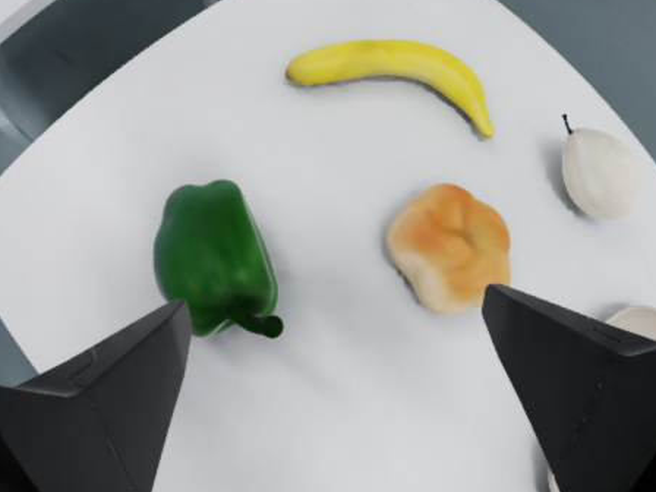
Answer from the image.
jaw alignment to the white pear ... 0.23 metres to the right / 0.03 metres up.
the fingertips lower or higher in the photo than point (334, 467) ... Higher.
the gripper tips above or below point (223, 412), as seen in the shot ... Above.
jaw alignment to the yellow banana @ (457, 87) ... 0.13 metres to the right / 0.07 metres up.
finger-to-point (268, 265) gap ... 0.14 metres.
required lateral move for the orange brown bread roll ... Right.
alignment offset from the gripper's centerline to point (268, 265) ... 0.03 metres to the left / 0.04 metres down.
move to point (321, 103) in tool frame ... 0.01 metres to the right / 0.05 metres up / 0.24 metres forward.
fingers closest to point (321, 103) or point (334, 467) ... Point (334, 467).
